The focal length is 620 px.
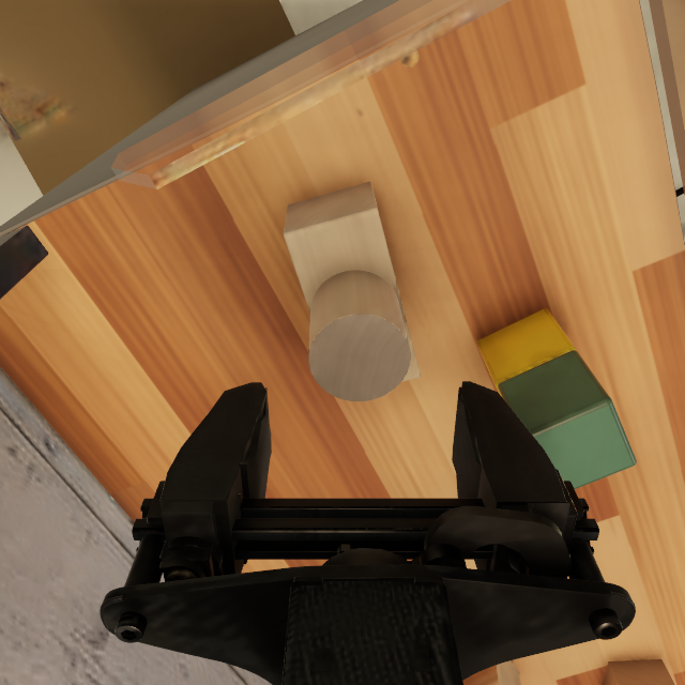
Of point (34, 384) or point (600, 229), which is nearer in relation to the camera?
point (600, 229)

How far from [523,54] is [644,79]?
1.55 inches

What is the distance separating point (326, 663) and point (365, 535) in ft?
0.115

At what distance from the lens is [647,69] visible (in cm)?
19.1

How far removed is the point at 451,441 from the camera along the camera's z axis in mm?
259

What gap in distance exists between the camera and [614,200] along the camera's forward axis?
0.691 feet

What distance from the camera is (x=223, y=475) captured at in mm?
133

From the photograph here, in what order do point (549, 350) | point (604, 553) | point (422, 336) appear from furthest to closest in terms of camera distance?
point (604, 553) → point (422, 336) → point (549, 350)

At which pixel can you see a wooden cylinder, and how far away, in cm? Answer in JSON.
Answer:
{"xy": [341, 310], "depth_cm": 16.6}

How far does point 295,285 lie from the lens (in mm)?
223

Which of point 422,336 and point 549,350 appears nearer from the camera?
point 549,350

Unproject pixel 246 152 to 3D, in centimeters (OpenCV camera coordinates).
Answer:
(-3.1, -6.1, 20.0)

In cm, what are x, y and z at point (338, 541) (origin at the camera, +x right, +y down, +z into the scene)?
(-0.1, 4.4, 13.7)

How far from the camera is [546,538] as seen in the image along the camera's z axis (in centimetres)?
12.0

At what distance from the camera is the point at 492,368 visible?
216 millimetres

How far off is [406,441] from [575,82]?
146 mm

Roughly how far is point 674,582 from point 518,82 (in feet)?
0.829

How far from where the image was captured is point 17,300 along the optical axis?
0.731 ft

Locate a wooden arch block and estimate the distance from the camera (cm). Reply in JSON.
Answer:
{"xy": [346, 234], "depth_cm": 18.4}

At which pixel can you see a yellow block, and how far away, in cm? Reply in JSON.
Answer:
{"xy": [548, 344], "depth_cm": 21.1}
